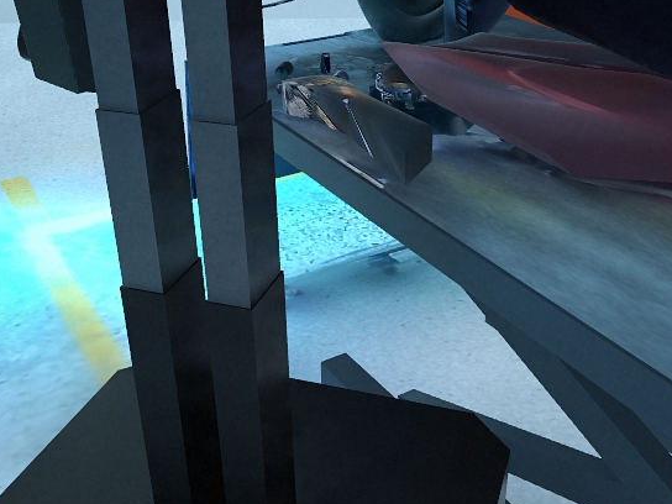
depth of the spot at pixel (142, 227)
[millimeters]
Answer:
829
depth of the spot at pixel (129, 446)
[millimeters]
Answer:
1184
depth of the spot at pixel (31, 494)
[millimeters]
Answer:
1108
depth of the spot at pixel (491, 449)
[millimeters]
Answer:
1162
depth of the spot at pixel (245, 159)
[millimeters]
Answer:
769
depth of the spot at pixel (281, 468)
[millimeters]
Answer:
978
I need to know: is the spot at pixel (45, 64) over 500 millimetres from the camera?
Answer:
yes
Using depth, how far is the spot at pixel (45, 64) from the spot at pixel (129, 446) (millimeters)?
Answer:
518
